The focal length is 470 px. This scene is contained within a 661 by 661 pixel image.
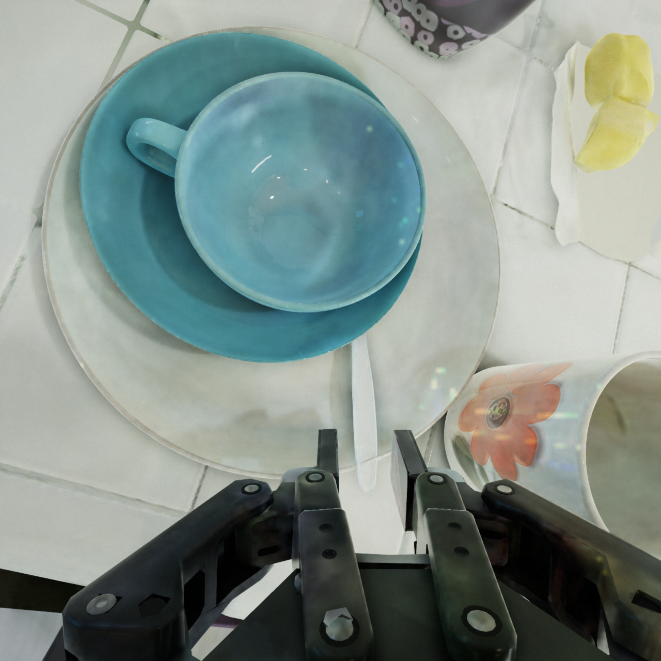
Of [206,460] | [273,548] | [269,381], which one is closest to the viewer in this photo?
[273,548]

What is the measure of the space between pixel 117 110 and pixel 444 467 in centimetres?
23.5

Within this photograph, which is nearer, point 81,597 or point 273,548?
point 81,597

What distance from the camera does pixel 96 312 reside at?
204 mm

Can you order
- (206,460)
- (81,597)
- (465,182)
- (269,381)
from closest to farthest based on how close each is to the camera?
(81,597) → (206,460) → (269,381) → (465,182)

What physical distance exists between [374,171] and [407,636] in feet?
0.622

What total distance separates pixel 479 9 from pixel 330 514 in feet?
0.879

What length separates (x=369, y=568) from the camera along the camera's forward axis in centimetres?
11.2

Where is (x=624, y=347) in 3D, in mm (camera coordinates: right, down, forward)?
(193, 11, 306)

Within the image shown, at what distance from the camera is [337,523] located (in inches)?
4.33

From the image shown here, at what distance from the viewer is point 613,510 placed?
0.732ft

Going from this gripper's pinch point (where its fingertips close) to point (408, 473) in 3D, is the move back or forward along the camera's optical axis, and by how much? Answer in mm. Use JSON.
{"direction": "back", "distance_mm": 37}

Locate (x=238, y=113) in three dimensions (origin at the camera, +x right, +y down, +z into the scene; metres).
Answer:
(-0.039, -0.093, 0.200)

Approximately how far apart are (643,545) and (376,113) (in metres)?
0.213

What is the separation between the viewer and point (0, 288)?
211mm

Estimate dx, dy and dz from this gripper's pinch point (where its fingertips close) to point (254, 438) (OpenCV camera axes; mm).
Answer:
(-49, 1, 32)

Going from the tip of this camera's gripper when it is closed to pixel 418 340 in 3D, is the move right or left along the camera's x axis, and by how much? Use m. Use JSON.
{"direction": "right", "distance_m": 0.034}

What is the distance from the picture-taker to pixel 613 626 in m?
0.092

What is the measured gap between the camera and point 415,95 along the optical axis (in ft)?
0.818

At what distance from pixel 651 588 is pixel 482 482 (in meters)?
0.138

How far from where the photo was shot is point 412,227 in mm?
198

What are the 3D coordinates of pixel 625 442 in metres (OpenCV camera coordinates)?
(0.150, 0.057, 0.237)

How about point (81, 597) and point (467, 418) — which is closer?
point (81, 597)

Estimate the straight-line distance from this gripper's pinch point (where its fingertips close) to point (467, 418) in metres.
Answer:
0.080

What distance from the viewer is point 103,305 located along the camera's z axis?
0.208 metres

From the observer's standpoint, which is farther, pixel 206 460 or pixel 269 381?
pixel 269 381

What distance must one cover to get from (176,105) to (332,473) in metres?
0.176
